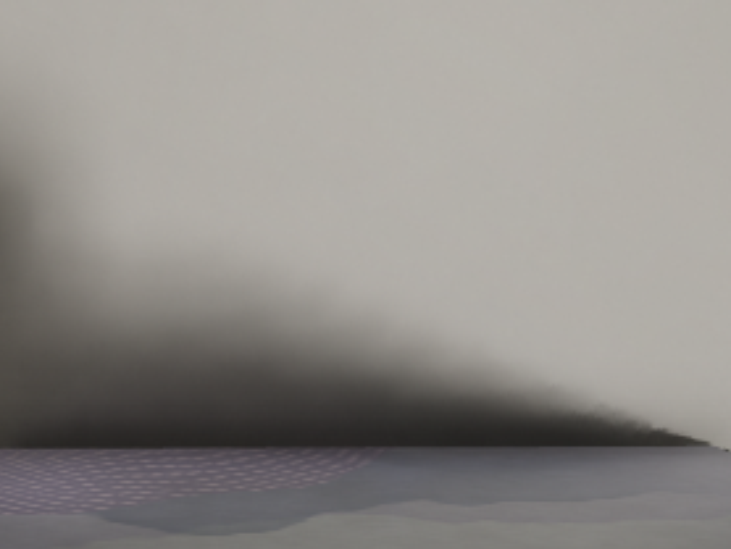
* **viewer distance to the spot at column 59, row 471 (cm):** 20.0
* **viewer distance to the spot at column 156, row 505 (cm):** 17.7
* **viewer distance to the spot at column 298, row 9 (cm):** 22.3
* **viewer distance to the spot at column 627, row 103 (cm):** 22.7
